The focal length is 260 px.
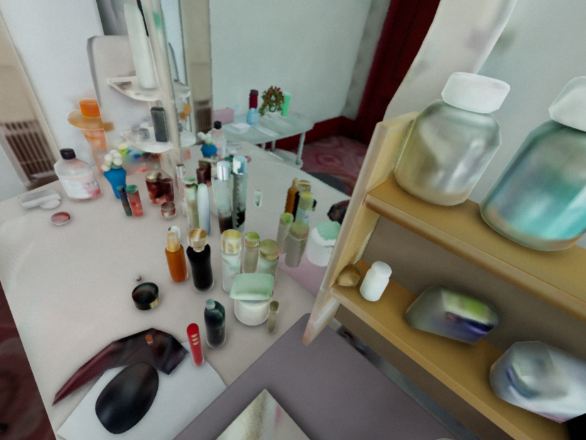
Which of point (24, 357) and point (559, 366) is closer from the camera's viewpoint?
point (559, 366)

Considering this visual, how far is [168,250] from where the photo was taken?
55.1 cm

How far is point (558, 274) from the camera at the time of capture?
212mm

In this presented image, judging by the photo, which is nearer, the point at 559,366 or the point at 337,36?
the point at 559,366

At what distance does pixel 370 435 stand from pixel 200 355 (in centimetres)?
29.5

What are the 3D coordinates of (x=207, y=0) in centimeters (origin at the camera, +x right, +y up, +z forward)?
(-16.4, 41.4, 48.6)

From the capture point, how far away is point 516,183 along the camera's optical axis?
0.737 feet

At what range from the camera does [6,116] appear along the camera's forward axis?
71.8 centimetres

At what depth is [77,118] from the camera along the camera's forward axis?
30.40 inches

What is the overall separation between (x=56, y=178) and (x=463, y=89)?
1.164 m

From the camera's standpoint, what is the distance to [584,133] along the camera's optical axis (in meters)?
0.190

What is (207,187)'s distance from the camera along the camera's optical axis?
77.0 cm

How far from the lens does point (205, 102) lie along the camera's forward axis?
0.613 metres

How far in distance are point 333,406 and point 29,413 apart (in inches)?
45.49

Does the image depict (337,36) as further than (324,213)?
No

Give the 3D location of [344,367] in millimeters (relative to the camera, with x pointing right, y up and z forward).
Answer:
(87, -254, 459)

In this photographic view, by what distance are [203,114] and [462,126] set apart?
580 mm
